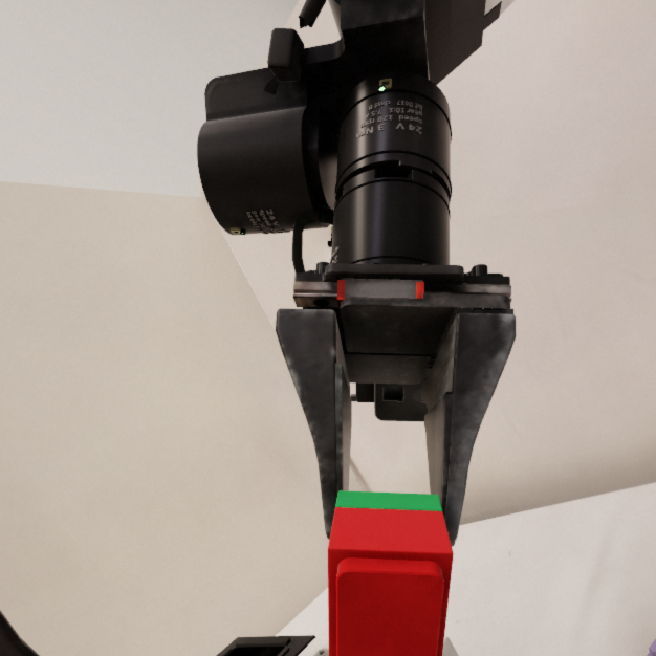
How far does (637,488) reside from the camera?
47.0 cm

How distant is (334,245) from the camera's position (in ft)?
0.689

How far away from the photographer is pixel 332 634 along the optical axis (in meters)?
0.102

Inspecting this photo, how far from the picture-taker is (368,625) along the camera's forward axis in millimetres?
95

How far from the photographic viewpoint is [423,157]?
20.6 centimetres

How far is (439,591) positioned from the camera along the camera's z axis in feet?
0.298

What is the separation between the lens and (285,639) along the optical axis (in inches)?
9.85

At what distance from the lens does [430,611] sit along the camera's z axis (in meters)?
0.092
